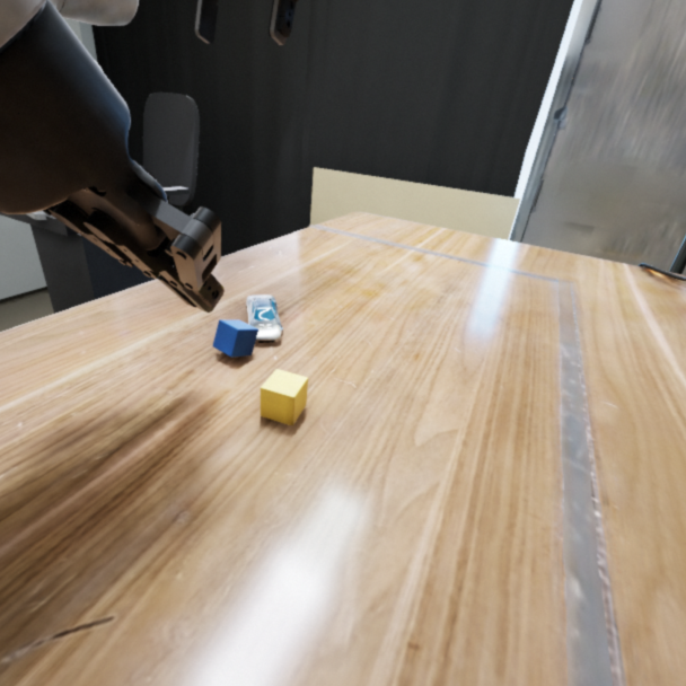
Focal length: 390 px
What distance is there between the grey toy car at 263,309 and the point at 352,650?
about 28.3 centimeters
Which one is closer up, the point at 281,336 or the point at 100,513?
the point at 100,513
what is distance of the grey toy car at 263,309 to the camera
about 38.6 centimeters
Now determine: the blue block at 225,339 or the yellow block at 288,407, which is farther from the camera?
the blue block
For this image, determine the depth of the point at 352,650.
about 16.9 centimeters
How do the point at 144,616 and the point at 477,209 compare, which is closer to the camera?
the point at 144,616
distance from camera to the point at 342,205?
about 214.0 centimeters
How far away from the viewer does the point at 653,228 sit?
about 167.3 centimeters
